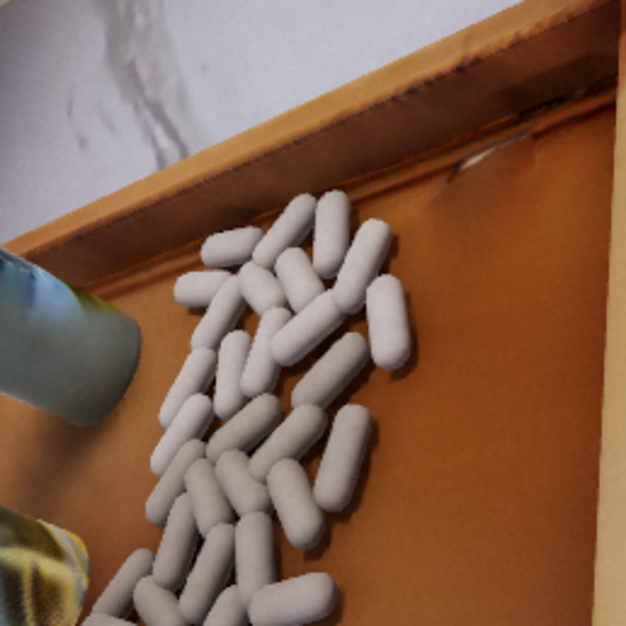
Estimate, in the real 3D scene, the distance from the white pill at (348, 420) to the spot at (57, 403). Roughly is fine.
I'd say 9 centimeters.
how far away is the spot at (445, 265) from the spot at (93, 588)
Roughly is fine.
It's about 10 centimeters.
Need to know if the spot at (561, 505) is further from the camera than the white pill at (348, 420).
no
depth from camera for the spot at (379, 171)
Roughly is fine.
About 27 centimeters.
Which one is more in the foreground, the spot at (445, 265) or the spot at (93, 588)?
The spot at (445, 265) is closest.
